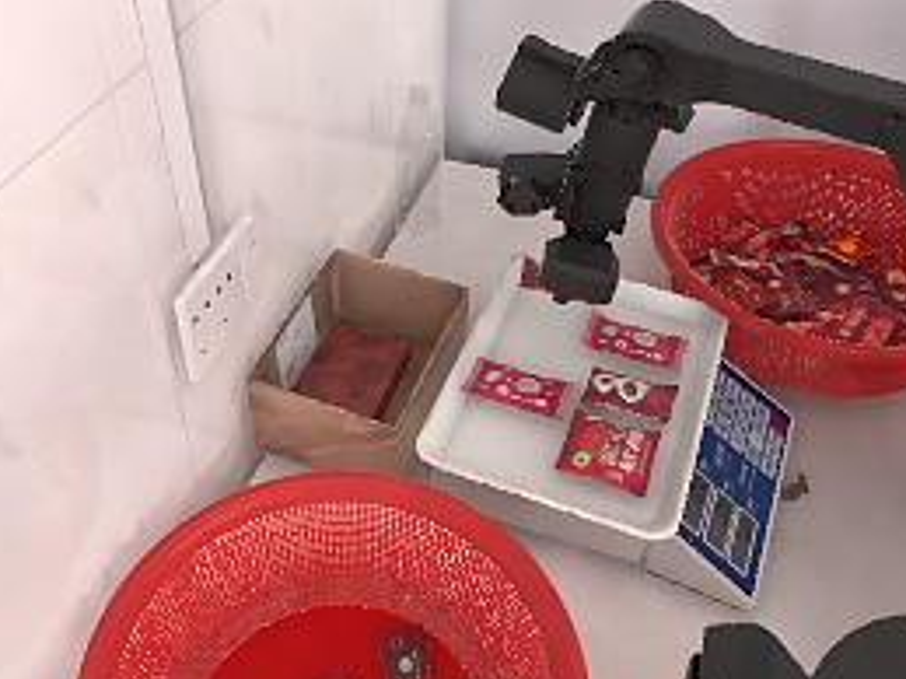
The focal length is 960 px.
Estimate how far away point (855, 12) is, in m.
1.062
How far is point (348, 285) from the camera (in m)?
1.050
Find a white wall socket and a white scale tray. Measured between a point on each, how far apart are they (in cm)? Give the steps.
White wall socket: pixel (218, 320), depth ≈ 77.7 cm
White scale tray: pixel (515, 330), depth ≈ 94.6 cm
Gap in the image plane ≈ 26.8 cm
Depth gap = 94.6 - 77.7 = 16.9 cm
Total distance = √(gap in the image plane² + depth gap²) = √(26.8² + 16.9²) = 31.7 cm
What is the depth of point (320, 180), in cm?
97.3
